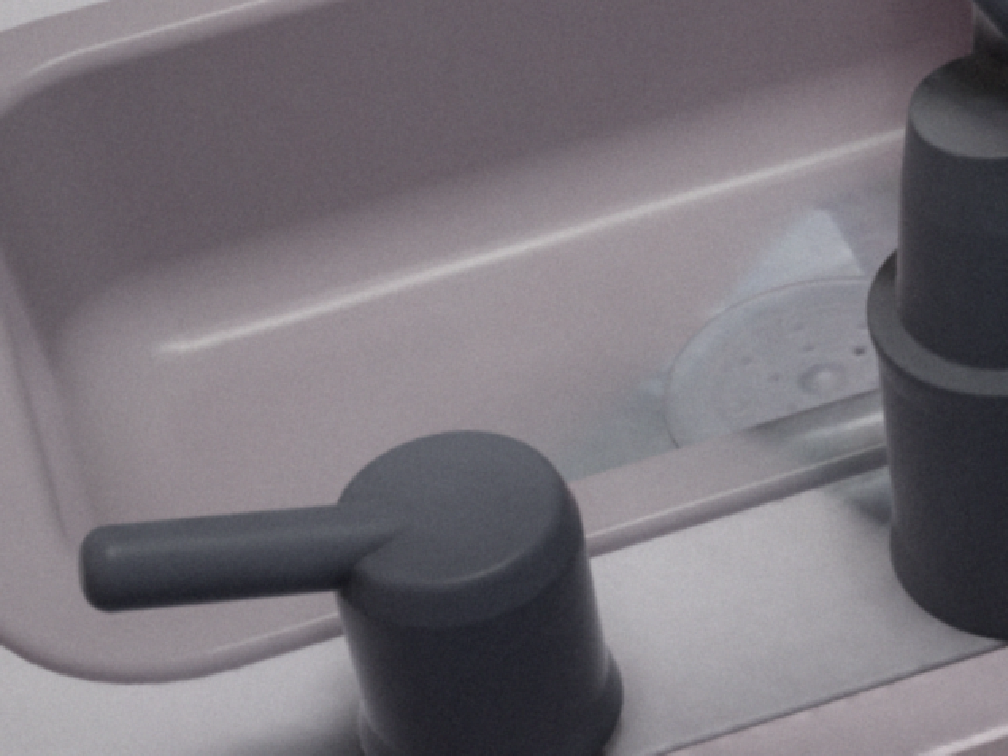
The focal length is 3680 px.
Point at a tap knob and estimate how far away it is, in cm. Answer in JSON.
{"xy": [529, 664], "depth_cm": 50.9}
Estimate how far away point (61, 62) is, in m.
0.674
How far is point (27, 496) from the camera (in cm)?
58.0
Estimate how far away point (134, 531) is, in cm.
49.5
